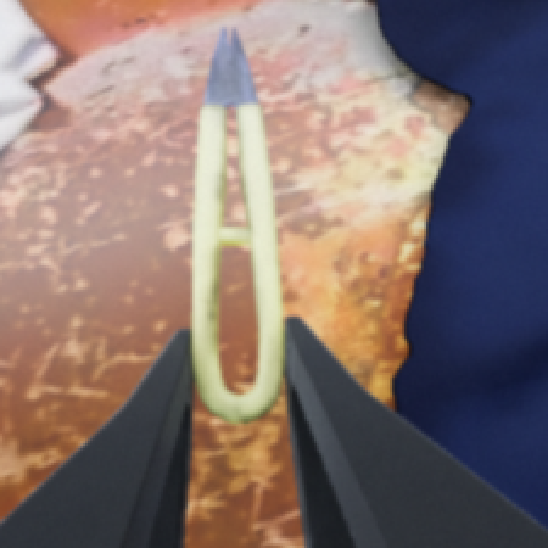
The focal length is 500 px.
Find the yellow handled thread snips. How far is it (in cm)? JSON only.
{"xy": [230, 407], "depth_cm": 10.0}
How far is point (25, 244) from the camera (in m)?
0.278
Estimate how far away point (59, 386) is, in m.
0.247
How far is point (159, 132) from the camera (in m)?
0.296
